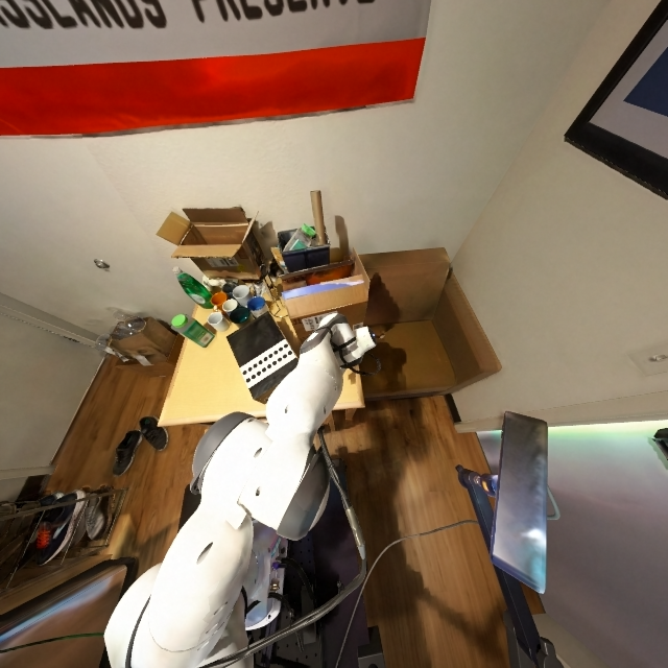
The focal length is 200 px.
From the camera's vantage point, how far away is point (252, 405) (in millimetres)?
873

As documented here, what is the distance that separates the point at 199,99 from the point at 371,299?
107.1 centimetres

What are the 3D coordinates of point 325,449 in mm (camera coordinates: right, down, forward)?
(-14, 177, 301)

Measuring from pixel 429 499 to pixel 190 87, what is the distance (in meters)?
2.27

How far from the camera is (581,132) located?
0.63 m

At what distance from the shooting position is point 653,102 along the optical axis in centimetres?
49.6

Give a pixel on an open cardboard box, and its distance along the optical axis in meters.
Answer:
(216, 246), 0.892 meters

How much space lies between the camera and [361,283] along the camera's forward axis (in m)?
0.78

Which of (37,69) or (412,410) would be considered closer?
(37,69)

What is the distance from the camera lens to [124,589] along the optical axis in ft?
3.66

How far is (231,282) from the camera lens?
3.650ft

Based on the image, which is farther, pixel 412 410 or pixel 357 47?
pixel 412 410

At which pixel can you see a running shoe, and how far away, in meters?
(55, 525), 1.054 meters

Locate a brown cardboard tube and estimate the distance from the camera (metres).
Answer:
(317,210), 0.800 metres

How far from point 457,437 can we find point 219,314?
5.937ft

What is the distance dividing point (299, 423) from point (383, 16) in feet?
3.50

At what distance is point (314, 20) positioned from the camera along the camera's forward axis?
540 millimetres

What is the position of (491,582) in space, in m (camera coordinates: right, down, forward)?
(0.892, 1.414, 1.113)

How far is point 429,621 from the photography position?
3.459ft

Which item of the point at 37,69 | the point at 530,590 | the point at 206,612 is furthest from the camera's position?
the point at 530,590
